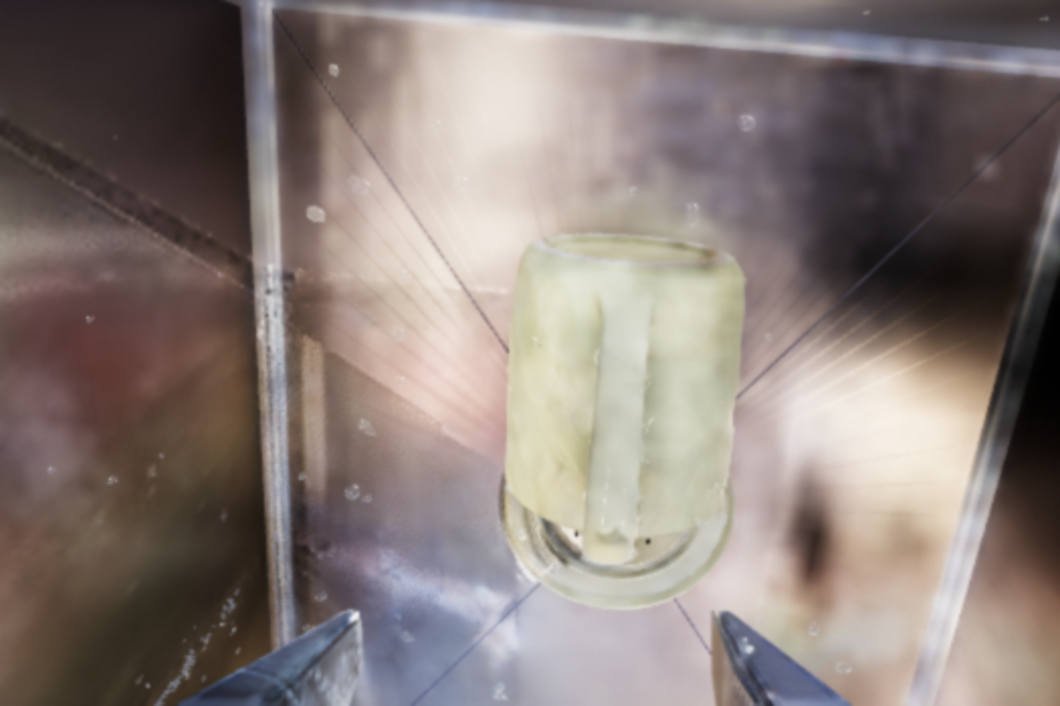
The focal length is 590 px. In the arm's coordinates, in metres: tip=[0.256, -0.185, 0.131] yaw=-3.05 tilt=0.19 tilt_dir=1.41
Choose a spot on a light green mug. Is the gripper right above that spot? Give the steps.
Light green mug: pixel (655, 450)
Spot straight below the gripper: (584, 393)
Offset right in the image ~ 0.023 m
Offset up in the image ~ -0.019 m
Image right, in the arm's axes = (cos(yaw), sin(yaw)) = (cos(-3.05), sin(-3.05)) = (-0.996, -0.091)
Image up, in the arm's axes = (-sin(yaw), cos(yaw)) = (0.091, -0.996)
Move = offset right * image right + offset up * image up = 0.023 * (-0.996, -0.091) + (-0.019) * (0.091, -0.996) = (-0.025, 0.017) m
Target = tip + move = (0.256, -0.185) + (-0.025, 0.017) = (0.231, -0.168) m
Distance to move = sqrt((-0.025)**2 + 0.017**2) = 0.030 m
Lined up (within 0.02 m)? 0.030 >= 0.02, so no
